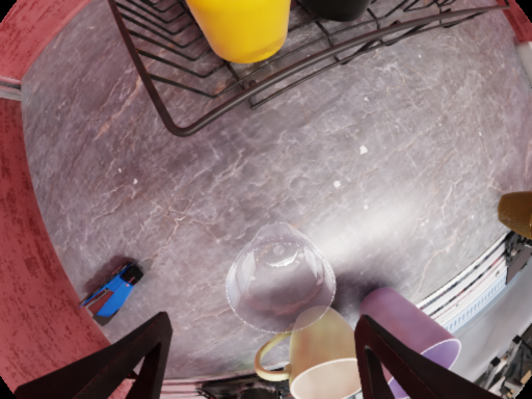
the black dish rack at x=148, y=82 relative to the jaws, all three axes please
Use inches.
left by 2.6 in / up by 4.5 in / forward by 2.2 in
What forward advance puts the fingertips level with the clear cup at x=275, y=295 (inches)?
3.6 in
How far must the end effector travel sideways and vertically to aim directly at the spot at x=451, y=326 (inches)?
right by 13.2 in / down by 8.4 in
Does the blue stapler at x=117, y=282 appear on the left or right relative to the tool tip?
left
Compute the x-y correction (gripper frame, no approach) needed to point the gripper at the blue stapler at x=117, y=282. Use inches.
left by 7.5 in / down by 3.6 in
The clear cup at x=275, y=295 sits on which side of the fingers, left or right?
right
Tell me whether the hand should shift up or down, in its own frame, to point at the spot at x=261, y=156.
up
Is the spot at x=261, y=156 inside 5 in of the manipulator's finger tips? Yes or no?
no
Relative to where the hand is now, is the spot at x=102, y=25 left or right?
left
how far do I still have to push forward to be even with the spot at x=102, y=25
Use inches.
8.7 in
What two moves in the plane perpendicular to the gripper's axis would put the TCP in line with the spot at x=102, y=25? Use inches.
left by 10.3 in / up by 11.0 in
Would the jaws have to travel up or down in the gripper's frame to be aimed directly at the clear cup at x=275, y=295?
down
